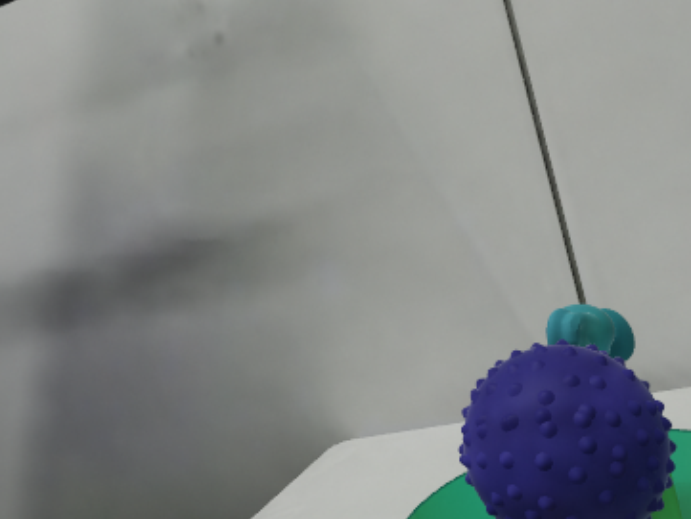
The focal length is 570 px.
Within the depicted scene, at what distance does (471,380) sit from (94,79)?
0.603m

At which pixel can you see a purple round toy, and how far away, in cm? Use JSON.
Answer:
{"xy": [546, 406], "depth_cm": 19.8}

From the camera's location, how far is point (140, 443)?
2.642 feet

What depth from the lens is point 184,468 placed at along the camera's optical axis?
77.8cm

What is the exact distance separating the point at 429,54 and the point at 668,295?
34.1cm

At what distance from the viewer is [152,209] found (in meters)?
0.762

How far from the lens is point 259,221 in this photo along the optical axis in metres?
0.700

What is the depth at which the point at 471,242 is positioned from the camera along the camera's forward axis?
1.957 feet

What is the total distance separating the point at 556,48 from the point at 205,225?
1.465 feet

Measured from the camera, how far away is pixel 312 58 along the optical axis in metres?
0.655

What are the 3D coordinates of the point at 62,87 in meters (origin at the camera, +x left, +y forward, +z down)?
(0.364, 0.803, -0.222)

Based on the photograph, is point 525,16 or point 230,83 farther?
point 230,83

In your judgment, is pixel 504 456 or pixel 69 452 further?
pixel 69 452

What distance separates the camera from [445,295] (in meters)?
0.613

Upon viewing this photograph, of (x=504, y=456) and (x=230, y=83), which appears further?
(x=230, y=83)

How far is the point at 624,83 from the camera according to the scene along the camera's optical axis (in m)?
0.526

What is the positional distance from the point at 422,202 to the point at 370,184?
0.062 meters

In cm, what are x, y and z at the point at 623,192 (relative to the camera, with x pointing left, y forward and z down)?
(-26.9, 53.3, -6.4)
